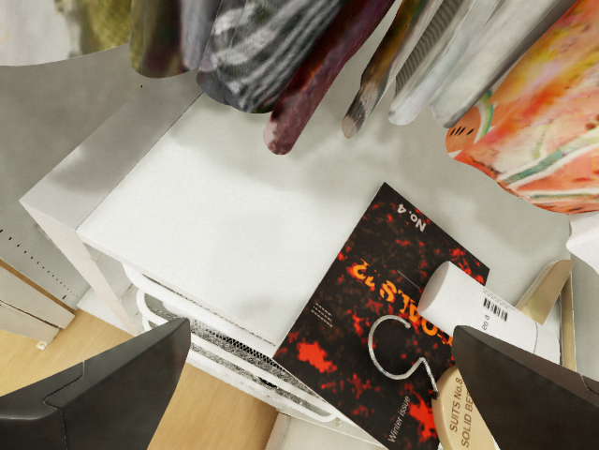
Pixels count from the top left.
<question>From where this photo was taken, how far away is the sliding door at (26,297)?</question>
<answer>610 millimetres</answer>
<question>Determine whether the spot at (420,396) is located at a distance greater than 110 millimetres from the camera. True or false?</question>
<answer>true</answer>
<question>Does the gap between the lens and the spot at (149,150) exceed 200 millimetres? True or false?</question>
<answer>true</answer>
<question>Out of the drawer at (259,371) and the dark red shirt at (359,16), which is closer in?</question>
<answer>the dark red shirt</answer>
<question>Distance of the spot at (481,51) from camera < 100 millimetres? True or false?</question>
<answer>false</answer>
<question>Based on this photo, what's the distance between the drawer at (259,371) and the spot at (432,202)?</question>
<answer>326 millimetres</answer>
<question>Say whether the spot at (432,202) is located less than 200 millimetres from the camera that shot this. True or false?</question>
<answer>false</answer>
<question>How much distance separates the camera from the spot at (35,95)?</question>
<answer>388 millimetres</answer>
